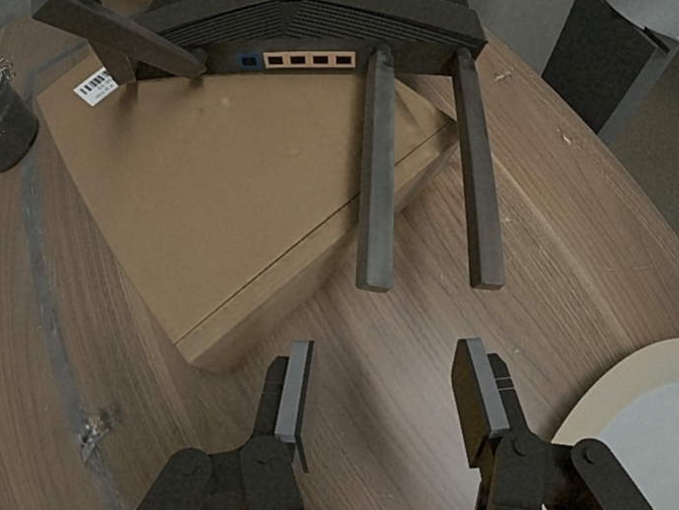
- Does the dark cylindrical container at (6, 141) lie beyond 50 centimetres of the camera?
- No
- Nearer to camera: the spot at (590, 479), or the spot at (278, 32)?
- The spot at (590, 479)
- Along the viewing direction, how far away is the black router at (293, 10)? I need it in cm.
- 23.4 centimetres
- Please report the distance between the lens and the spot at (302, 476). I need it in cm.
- 21.7 centimetres
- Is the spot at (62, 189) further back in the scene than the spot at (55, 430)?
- Yes
